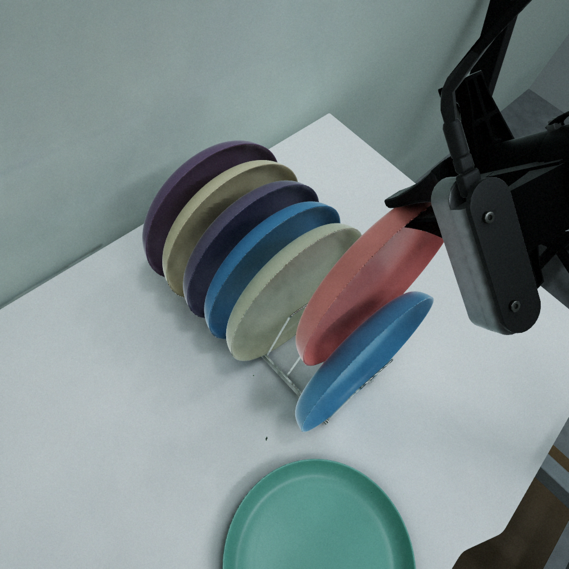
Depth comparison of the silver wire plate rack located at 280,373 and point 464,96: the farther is the silver wire plate rack located at 280,373.
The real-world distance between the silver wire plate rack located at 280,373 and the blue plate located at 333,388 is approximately 6.7 centimetres.
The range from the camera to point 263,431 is 56.0 centimetres.
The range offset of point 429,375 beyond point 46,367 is 9.1 centimetres.
